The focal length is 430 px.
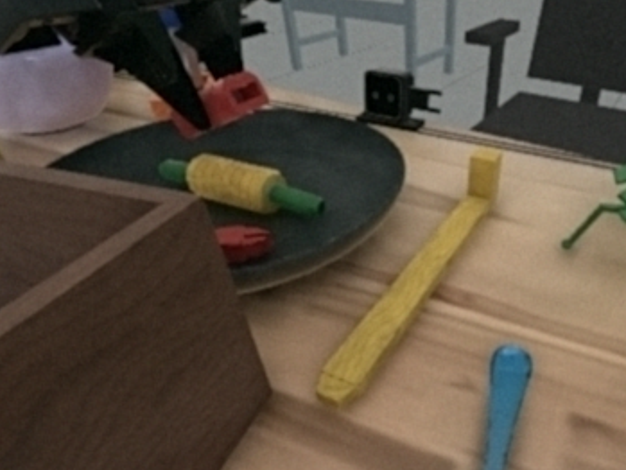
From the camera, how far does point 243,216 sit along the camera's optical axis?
1.128 ft

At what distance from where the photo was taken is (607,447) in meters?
0.15

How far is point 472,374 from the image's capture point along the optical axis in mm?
193

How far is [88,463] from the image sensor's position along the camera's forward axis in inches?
5.25

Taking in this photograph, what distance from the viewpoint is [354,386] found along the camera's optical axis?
0.637ft

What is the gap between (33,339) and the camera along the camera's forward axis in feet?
0.39

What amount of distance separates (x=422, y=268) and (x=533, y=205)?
0.428ft

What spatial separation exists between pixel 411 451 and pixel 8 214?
0.18m

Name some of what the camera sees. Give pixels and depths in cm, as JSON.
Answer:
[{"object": "bar", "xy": [350, 382], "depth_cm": 19.5}, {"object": "corn cob", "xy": [221, 176], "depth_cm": 33.8}]

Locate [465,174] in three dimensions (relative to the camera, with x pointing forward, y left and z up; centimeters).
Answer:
(36.4, -14.6, 5.2)

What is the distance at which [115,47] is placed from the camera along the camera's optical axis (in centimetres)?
33.3

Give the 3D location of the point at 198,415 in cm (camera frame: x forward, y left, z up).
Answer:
(16.8, 3.4, -6.6)

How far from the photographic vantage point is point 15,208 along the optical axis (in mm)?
194
